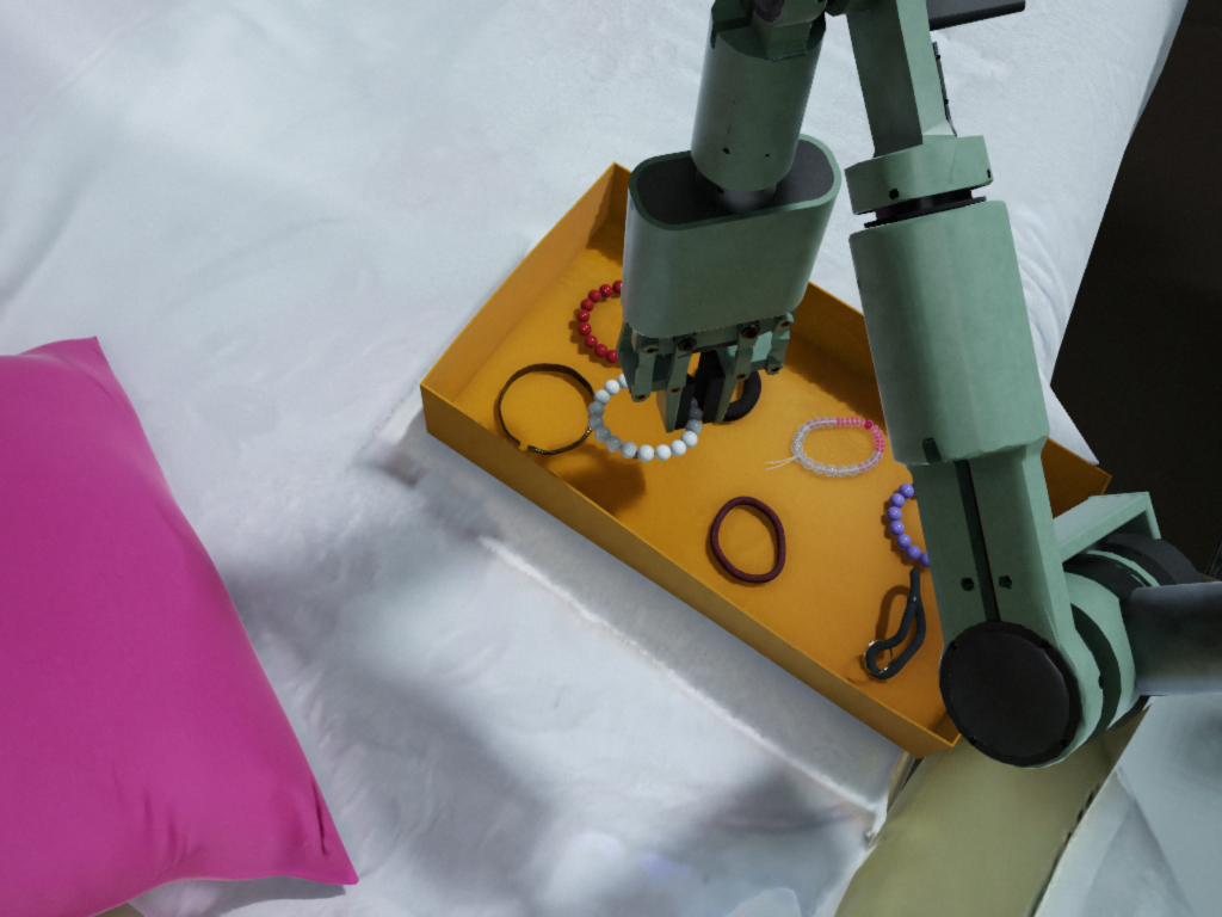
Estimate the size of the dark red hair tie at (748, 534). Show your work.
Real size: about 5.4 cm
Endpoints: (748, 496), (748, 582)
Size in the image = 582 - 496 = 86 px
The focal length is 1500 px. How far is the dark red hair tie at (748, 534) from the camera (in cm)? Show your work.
Depth = focal length * real size / size in the image = 1500 * 5.4 / 86 = 94.2 cm
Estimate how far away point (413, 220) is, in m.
1.039
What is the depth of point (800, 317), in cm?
96.7
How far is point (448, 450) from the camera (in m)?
0.944
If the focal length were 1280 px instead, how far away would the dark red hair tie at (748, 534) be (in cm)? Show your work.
Depth = focal length * real size / size in the image = 1280 * 5.4 / 86 = 80.4 cm
